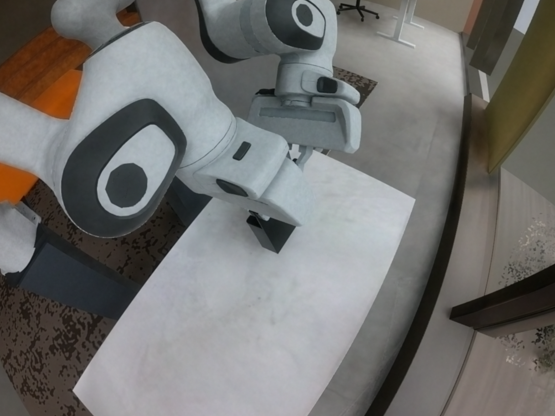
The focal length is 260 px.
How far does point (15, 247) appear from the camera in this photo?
37.1 centimetres

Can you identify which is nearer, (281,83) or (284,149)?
(284,149)

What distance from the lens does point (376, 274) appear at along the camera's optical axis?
0.478 metres

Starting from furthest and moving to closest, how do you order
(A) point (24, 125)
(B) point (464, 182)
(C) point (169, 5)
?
1. (B) point (464, 182)
2. (C) point (169, 5)
3. (A) point (24, 125)

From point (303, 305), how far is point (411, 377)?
0.912 meters

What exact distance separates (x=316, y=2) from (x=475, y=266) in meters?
1.449

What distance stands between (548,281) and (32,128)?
1.136m

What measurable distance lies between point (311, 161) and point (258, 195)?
0.410 meters

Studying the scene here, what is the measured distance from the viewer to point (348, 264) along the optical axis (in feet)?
1.610

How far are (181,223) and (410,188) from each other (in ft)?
4.455

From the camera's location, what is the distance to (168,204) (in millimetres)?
1457

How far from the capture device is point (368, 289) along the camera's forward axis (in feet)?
1.522

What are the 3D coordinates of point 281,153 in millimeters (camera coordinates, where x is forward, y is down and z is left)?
(241, -50, -4)

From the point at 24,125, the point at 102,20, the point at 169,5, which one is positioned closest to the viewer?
the point at 24,125

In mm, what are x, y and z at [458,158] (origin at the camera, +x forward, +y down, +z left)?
(1601, -365, -1319)

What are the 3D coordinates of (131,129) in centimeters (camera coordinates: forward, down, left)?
(15.3, -5.3, 9.8)

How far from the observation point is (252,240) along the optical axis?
52.1cm

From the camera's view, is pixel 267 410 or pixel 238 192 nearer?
pixel 238 192

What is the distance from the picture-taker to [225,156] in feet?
0.785

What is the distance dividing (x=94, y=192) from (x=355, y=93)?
1.117 ft

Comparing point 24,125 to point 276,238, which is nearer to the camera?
point 24,125

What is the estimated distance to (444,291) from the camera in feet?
3.568

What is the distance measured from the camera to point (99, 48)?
13.9 cm
